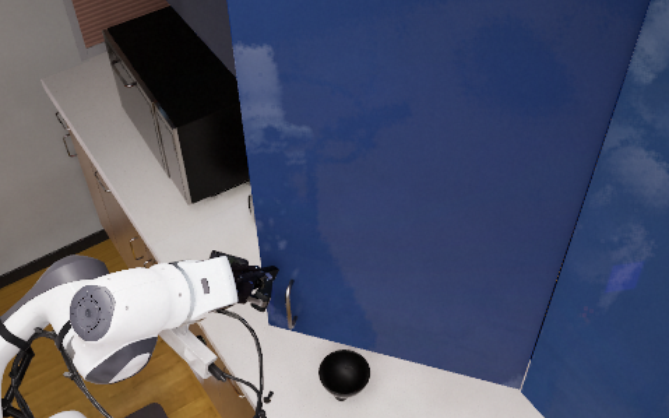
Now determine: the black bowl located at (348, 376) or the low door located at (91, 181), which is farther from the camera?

The low door.

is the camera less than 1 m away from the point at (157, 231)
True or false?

False.

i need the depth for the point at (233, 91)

2.18 m.

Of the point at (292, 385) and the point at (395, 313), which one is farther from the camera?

The point at (292, 385).

